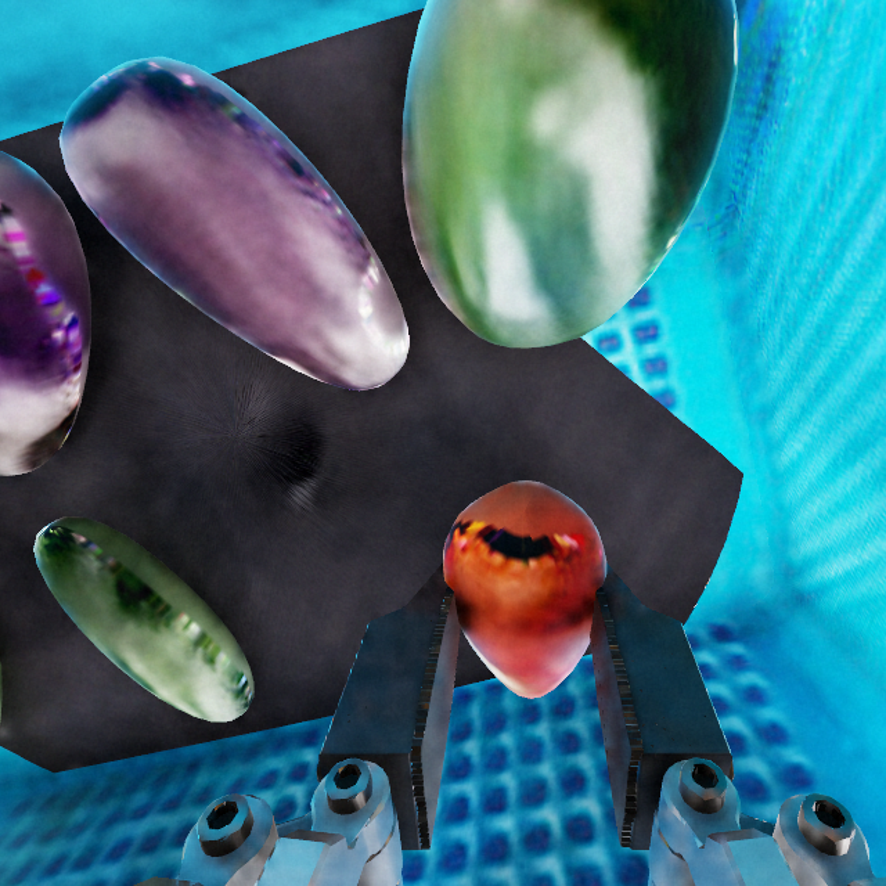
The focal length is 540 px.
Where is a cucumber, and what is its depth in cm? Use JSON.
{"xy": [143, 634], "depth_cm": 14.4}
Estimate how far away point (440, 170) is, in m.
0.098
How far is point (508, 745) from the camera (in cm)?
15.7
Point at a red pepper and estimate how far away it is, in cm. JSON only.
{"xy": [499, 565], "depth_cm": 9.7}
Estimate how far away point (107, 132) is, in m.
0.097
